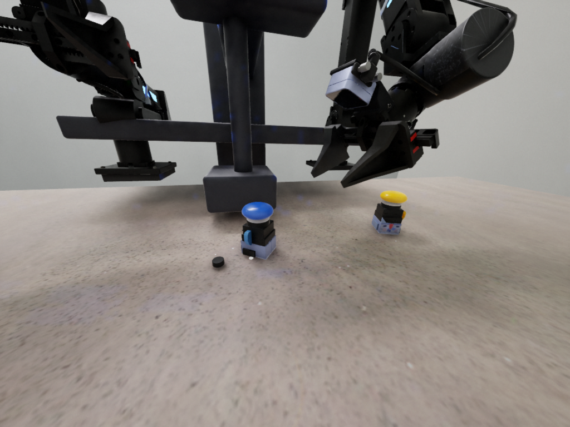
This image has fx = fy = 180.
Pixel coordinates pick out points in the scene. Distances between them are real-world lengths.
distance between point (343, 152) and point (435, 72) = 133 millimeters
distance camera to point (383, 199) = 307 millimeters
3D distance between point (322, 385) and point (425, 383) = 70 millimeters
